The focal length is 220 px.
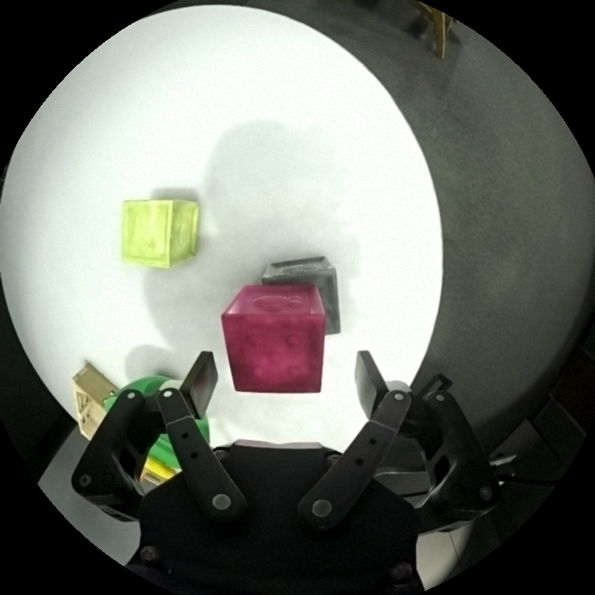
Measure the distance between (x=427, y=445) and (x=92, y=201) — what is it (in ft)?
1.25

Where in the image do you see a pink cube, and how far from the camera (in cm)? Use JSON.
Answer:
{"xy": [258, 349], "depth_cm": 11.8}

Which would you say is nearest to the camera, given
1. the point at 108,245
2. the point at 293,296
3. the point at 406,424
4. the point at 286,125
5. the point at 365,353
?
the point at 406,424

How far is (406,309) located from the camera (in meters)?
0.23

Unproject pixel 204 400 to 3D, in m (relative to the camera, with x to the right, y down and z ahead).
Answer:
(-0.049, 0.054, 0.101)

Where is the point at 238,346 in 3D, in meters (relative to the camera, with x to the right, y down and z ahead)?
(-0.033, 0.027, 0.118)

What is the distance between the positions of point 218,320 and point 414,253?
22.0cm

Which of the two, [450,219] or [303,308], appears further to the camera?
[450,219]

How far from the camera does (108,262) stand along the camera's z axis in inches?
7.88

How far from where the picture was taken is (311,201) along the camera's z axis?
18.8cm

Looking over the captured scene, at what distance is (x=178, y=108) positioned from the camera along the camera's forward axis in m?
0.15

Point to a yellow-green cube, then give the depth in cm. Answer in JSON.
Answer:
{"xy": [150, 225], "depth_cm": 14.1}

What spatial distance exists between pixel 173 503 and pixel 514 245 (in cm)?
172.9

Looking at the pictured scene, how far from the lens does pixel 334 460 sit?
58 mm

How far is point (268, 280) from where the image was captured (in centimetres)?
15.7

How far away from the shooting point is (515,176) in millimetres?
744

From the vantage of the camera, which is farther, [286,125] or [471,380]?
[471,380]

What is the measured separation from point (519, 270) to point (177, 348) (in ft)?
6.05

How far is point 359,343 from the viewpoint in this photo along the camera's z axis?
0.786ft
